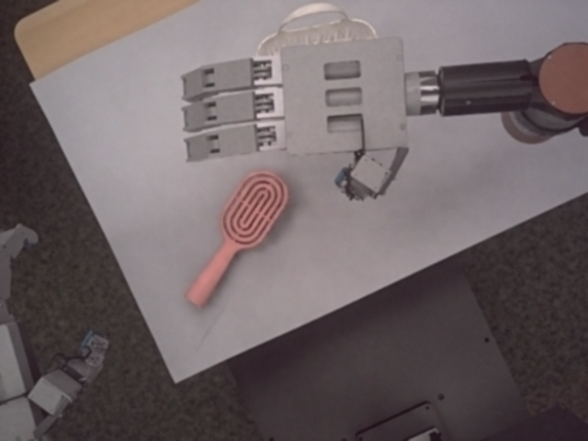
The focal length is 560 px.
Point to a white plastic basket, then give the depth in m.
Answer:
(367, 28), 0.728 m

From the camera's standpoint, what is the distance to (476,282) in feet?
4.943

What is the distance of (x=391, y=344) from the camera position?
113.7 cm

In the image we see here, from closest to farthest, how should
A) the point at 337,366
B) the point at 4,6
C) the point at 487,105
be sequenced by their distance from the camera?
1. the point at 487,105
2. the point at 337,366
3. the point at 4,6

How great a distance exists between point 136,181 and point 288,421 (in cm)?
60.6

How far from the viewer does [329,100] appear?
525mm

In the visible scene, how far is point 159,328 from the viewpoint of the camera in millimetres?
840

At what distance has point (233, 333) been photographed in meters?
0.839

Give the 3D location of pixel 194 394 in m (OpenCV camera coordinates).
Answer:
(-0.274, 0.478, 1.530)

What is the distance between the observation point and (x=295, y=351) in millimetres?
1141

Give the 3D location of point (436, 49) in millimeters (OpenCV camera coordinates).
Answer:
(210, -252, 821)

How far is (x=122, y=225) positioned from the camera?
32.98 inches

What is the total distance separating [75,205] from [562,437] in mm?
1367

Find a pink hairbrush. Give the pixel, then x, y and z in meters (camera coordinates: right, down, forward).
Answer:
[230,247], at (-0.092, 0.039, 0.807)

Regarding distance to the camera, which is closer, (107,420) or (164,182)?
(164,182)

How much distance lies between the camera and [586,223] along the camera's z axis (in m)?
1.496

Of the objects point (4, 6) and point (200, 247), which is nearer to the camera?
point (200, 247)

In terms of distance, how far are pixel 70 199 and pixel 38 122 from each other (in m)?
0.227

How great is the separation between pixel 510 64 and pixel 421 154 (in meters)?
0.326
